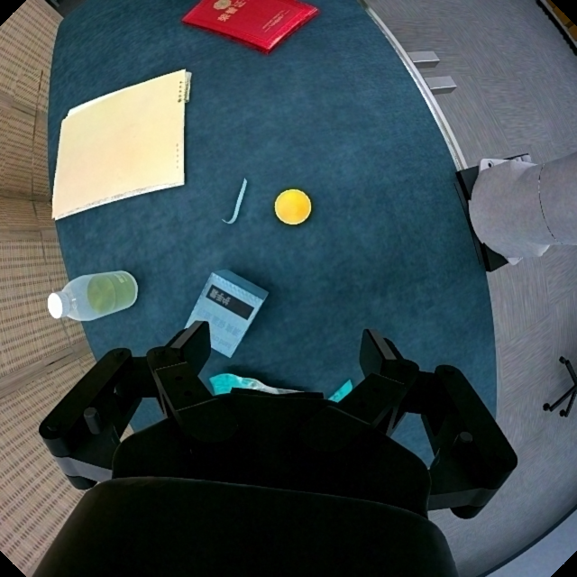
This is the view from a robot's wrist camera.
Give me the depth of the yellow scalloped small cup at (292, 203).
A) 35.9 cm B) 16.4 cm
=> A
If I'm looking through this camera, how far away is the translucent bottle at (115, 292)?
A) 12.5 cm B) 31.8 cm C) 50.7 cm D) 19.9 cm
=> B
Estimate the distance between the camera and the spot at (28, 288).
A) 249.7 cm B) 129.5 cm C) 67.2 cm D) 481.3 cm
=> C
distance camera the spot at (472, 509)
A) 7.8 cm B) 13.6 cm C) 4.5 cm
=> C
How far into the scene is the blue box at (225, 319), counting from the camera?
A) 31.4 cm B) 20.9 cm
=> A
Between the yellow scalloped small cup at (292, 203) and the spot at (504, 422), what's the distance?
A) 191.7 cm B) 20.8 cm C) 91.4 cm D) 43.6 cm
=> A
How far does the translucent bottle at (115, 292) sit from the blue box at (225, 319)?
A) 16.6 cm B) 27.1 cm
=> A
